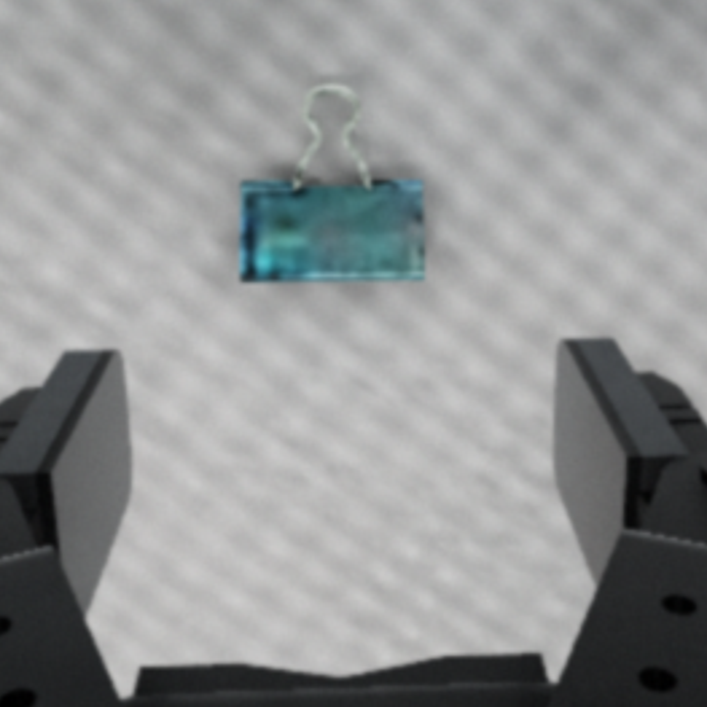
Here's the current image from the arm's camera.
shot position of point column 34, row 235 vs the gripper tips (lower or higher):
Higher.
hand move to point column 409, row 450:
Right by 13 mm, then down by 41 mm, then forward by 71 mm.
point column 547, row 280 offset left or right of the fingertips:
Right by 40 mm.
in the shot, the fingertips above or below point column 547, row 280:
Below.
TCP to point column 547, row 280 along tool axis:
71 mm.
